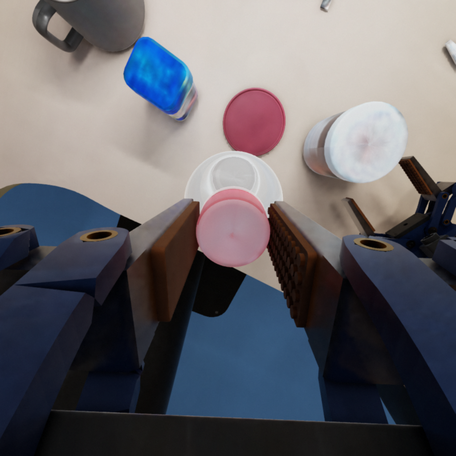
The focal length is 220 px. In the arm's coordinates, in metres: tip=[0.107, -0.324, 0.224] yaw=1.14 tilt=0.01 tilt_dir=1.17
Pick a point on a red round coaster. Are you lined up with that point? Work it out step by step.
Red round coaster: pixel (246, 125)
Spot straight below the gripper: (231, 177)
Gap right in the image ≈ 0.021 m
Gap up in the image ≈ 0.071 m
Image right, in the arm's axes = (cos(yaw), sin(yaw)) = (cos(1.14), sin(1.14)) = (0.418, 0.909)
Image up, in the arm's axes = (-sin(yaw), cos(yaw)) = (-0.909, 0.418)
Move = gap right · image right + gap up · image up = 0.021 · (0.418, 0.909) + 0.071 · (-0.909, 0.418) = (-0.056, 0.049) m
Goal = tip + move = (0.107, -0.324) + (-0.056, 0.049) = (0.051, -0.275) m
Length of the move = √((-0.056)² + 0.049²) = 0.074 m
Lined up (within 0.02 m)? 0.074 ≥ 0.02, so no
